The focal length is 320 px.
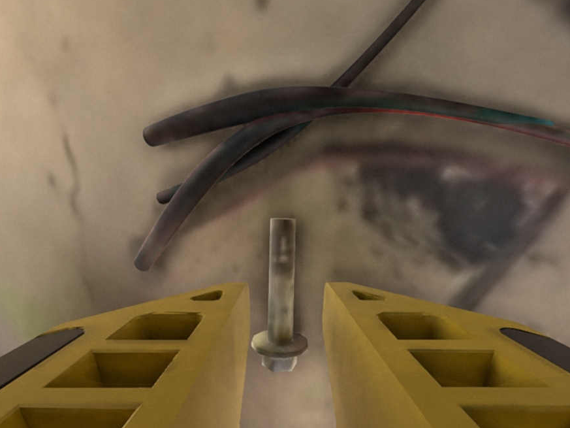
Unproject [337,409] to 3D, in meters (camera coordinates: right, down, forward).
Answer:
(0.010, 0.039, 0.065)

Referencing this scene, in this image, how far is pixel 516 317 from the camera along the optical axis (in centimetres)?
7.1

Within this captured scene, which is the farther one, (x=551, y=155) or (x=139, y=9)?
(x=139, y=9)

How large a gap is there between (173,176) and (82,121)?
4.2 cm

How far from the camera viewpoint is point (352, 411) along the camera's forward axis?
0.053 m

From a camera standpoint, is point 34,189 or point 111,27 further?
point 34,189

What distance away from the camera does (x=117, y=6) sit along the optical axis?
9.7 centimetres

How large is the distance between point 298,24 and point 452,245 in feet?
0.210

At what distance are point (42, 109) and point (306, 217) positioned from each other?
10.6 centimetres

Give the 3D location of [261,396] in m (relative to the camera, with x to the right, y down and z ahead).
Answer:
(-0.007, 0.055, 0.098)

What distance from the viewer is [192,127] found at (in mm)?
85

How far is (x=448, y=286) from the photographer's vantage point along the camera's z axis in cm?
7.5

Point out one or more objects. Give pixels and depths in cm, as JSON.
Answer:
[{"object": "grey bolt", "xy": [278, 354], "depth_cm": 7.7}]

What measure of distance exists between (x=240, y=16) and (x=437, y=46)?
4.9 cm

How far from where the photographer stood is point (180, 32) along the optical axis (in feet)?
0.296

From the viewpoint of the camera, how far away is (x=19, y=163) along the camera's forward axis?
0.402ft

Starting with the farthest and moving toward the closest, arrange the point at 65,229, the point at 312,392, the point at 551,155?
the point at 65,229 > the point at 312,392 > the point at 551,155

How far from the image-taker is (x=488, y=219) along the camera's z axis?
0.231 feet
